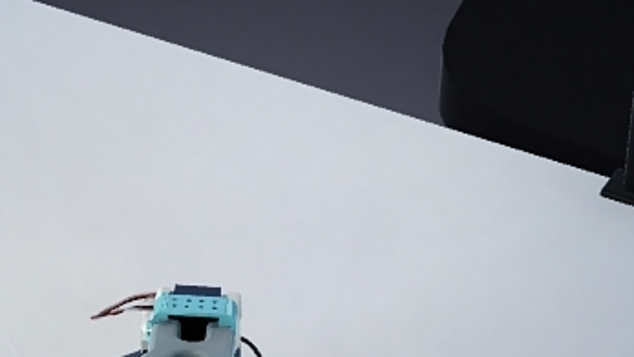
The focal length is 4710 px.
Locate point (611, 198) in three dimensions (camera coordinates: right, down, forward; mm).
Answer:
(209, 14, 3350)

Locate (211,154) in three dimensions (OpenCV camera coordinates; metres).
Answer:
(-0.076, -0.017, 3.369)

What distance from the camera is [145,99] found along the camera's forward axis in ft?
11.228

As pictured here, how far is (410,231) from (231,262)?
13.3 cm

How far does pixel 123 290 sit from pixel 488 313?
0.251 metres

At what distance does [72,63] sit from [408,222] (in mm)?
305

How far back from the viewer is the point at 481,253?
328.8cm

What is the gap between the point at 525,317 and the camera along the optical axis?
3229 mm

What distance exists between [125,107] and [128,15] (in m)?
1.478

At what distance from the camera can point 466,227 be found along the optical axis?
10.867ft

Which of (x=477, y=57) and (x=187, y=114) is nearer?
(x=187, y=114)

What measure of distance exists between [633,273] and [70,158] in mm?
411

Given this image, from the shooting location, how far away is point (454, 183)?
335.6cm

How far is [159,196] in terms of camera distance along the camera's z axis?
3.323 metres

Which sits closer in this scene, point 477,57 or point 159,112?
point 159,112

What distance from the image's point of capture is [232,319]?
2897mm

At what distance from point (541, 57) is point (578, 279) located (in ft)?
2.423

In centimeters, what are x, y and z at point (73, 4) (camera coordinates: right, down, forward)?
(-25.3, -18.0, 489.7)

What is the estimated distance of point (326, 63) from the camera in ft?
15.854

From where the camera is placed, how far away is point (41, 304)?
3.212 metres
